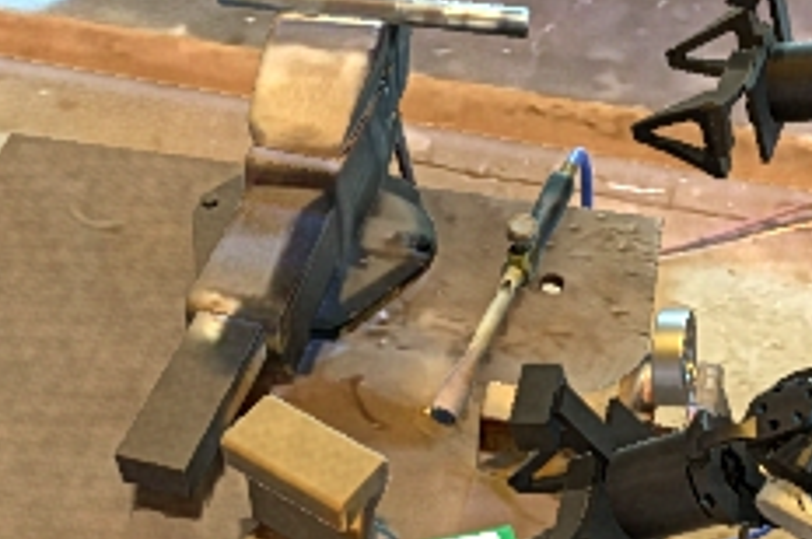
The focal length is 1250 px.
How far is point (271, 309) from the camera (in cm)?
96.0
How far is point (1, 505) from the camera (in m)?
0.915
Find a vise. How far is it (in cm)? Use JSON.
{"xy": [320, 85], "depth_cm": 101.2}
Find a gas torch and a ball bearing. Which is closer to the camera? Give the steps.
Gas torch: at (558, 194), depth ~ 111.0 cm
Ball bearing: at (673, 386), depth ~ 80.4 cm
Comparison: 80.4 < 111.0
Closer: ball bearing
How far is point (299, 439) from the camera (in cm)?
81.9
